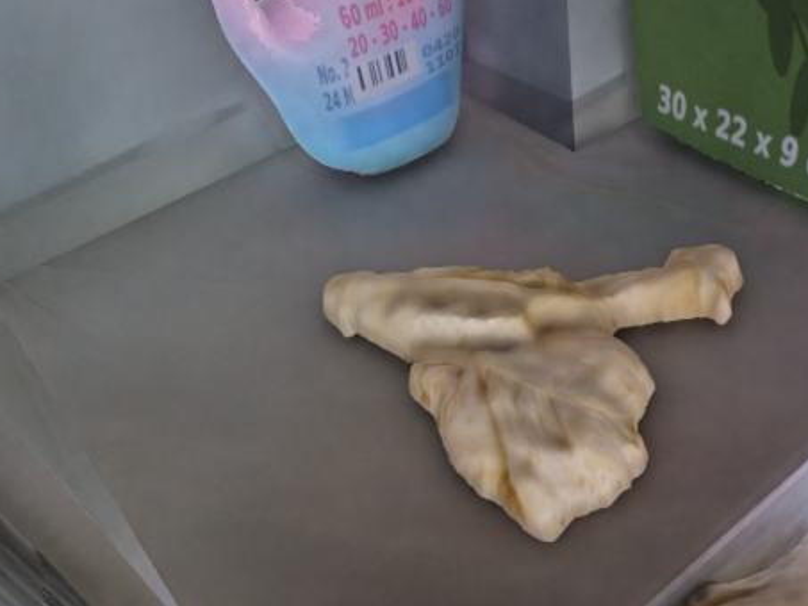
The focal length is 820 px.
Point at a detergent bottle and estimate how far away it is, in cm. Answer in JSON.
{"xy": [334, 72], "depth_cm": 59.2}
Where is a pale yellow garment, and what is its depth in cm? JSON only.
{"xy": [521, 425], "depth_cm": 44.2}
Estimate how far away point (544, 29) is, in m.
0.62
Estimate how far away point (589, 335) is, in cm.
48.6
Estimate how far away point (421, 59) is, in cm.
63.1
